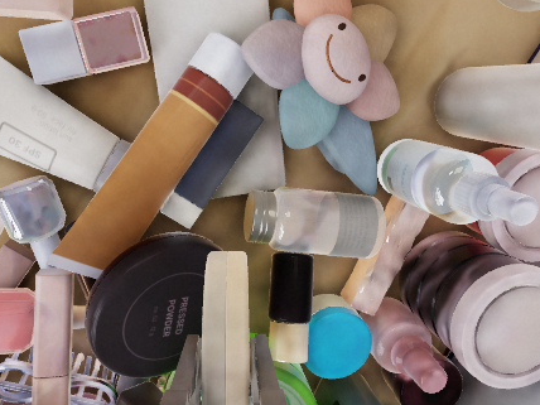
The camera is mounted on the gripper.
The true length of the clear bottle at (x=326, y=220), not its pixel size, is 7 cm.
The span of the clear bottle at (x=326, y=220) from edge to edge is 4 cm.
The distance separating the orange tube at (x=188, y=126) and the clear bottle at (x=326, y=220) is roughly 10 cm.
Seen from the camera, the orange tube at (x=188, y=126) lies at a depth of 23 cm.
